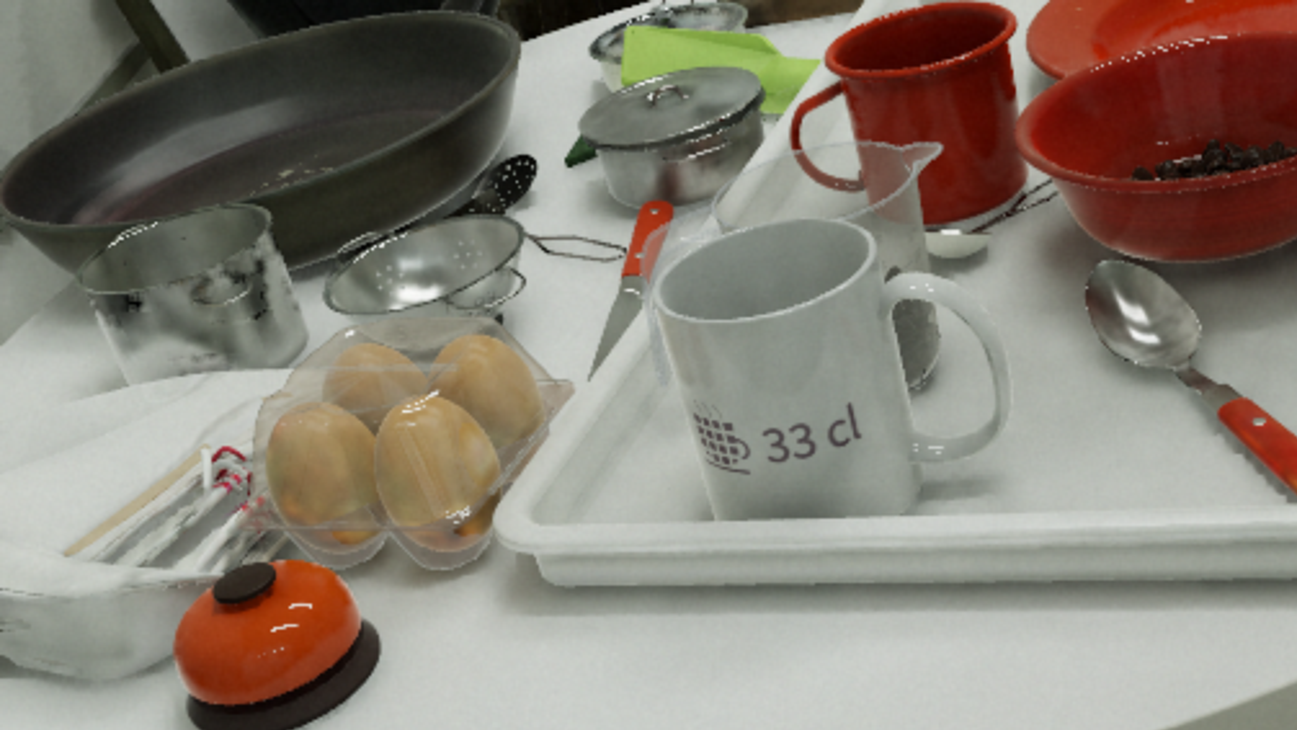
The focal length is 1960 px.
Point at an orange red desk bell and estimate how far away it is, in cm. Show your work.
Position in the image: (282, 653)
Edges: (185, 704), (352, 593)
Span in pixels = √((352 − 185)² + (704 − 593)²) = 201 px
Real span ≈ 7.1 cm
Distance = focal length × real span / span in pixels = 1960 × 7.1 / 201 = 69.2 cm
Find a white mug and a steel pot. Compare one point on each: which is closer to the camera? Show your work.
White mug: pixel (803, 331), depth ≈ 65.9 cm
Steel pot: pixel (204, 285), depth ≈ 91.1 cm
Depths: 65.9 < 91.1
Closer to the camera: white mug
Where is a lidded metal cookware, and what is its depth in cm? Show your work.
Position in the image: (738, 86)
Edges: (577, 128), (760, 82)
Span in pixels = √((760 − 577)² + (128 − 82)²) = 189 px
Real span ≈ 10.0 cm
Distance = focal length × real span / span in pixels = 1960 × 10.0 / 189 = 103.7 cm
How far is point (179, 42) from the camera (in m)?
2.177
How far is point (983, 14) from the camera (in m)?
0.933
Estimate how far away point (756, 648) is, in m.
0.668
